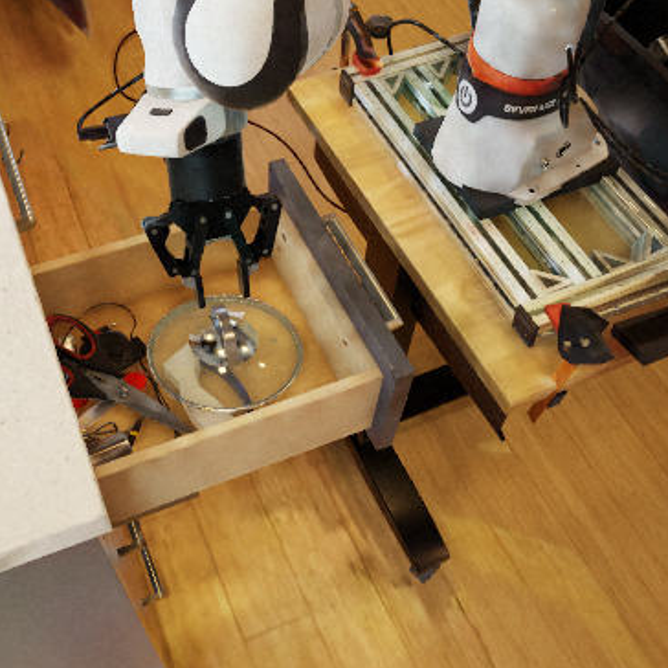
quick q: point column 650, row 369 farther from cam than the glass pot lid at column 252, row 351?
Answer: Yes
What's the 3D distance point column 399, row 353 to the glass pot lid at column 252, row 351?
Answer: Around 173 millimetres
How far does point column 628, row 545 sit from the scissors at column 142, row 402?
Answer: Around 1168 millimetres
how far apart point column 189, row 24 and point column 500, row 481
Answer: Around 1304 millimetres
